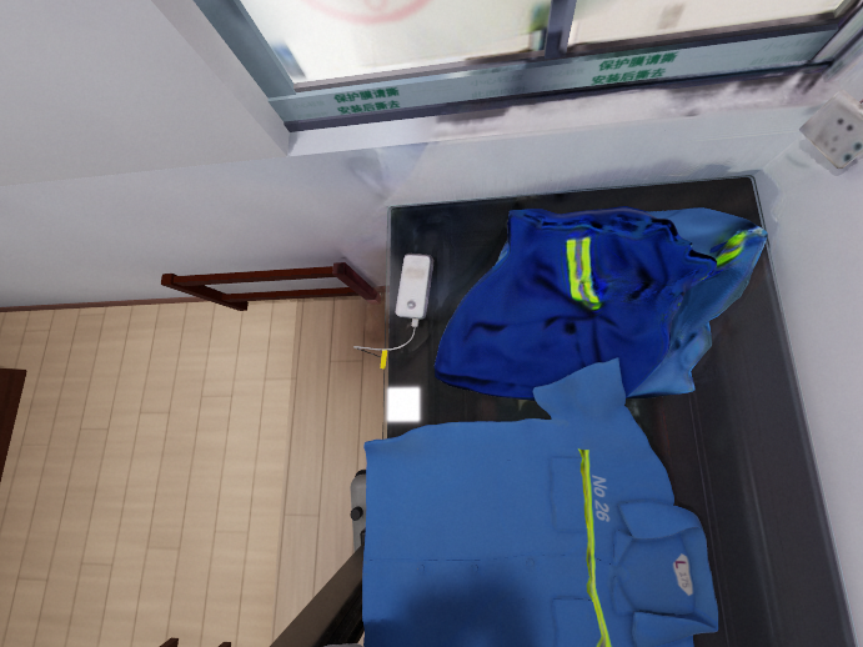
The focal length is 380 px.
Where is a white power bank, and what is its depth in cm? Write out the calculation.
Pixel: (411, 267)
Opposite edges: (409, 318), (419, 253)
Size in pixels = sqrt((419 - 409)^2 + (318 - 253)^2) = 66 px
True size: about 15.9 cm
Depth = focal length * true size / size in pixels = 380 * 15.9 / 66 = 91.5 cm
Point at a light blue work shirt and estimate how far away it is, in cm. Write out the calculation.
Pixel: (465, 593)
Opposite edges: (362, 573), (711, 573)
Size in pixels = 711 - 362 = 349 px
True size: about 68.0 cm
Depth = focal length * true size / size in pixels = 380 * 68.0 / 349 = 74.0 cm
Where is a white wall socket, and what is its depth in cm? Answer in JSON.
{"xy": [831, 131], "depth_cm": 62.2}
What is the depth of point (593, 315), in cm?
78.7
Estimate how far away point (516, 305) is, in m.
0.844
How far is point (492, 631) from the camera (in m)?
0.739
